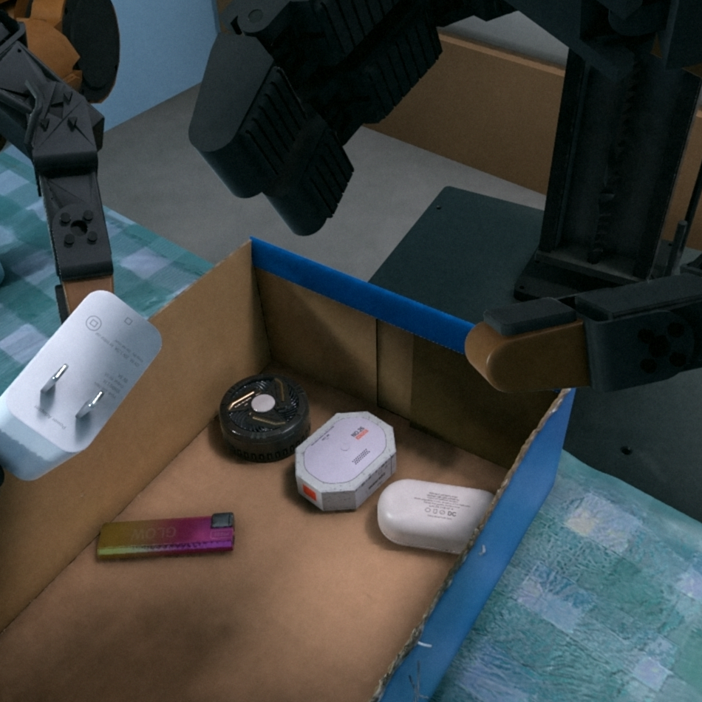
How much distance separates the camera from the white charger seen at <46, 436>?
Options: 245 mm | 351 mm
245 mm
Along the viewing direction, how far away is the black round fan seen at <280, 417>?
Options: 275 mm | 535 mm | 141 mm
535 mm
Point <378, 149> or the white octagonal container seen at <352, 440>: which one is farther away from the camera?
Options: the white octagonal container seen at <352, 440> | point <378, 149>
point <378, 149>
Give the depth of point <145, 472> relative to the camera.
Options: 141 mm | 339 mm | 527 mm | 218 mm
527 mm
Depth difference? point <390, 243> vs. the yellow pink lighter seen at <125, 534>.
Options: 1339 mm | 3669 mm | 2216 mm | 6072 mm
1339 mm
